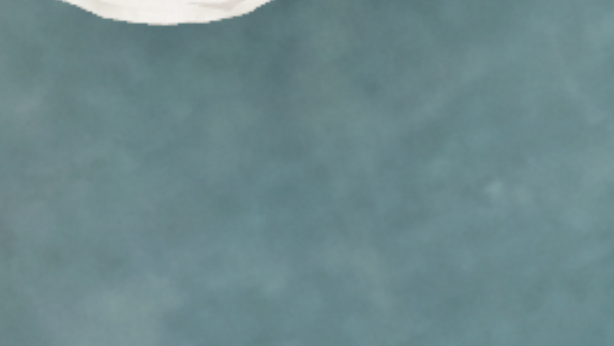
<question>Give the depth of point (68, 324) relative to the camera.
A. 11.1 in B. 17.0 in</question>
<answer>B. 17.0 in</answer>
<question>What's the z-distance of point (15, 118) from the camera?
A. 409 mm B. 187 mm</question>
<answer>A. 409 mm</answer>
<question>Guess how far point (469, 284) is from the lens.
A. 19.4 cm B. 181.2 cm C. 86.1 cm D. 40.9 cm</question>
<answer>D. 40.9 cm</answer>
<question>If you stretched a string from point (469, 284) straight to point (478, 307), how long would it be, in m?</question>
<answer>0.009 m</answer>
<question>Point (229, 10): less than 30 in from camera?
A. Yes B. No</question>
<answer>A. Yes</answer>
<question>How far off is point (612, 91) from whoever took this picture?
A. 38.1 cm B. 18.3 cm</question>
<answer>A. 38.1 cm</answer>
